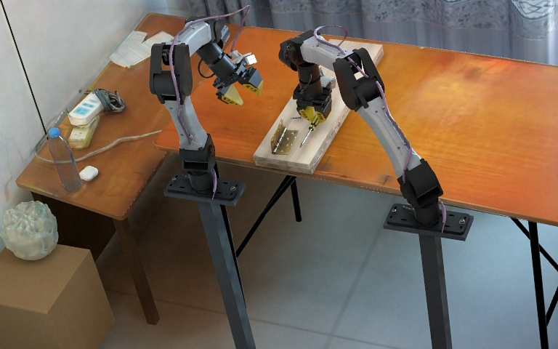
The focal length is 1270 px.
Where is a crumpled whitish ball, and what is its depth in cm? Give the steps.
Pixel: (38, 238)
Opposite edges: (29, 201), (29, 260)
Size in the image = 260 − 201 = 59 px
Physical size ≈ 17.9 cm
Distance from the camera = focal length × physical size / size in the image = 1270 × 17.9 / 59 = 385.3 cm
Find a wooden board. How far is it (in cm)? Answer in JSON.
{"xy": [333, 134], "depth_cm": 346.1}
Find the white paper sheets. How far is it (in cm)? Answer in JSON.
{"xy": [139, 51], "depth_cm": 431.6}
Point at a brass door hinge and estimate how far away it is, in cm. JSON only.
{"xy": [282, 137], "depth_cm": 343.9}
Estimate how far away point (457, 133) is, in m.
3.40
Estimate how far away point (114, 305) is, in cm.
415.4
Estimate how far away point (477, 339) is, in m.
3.83
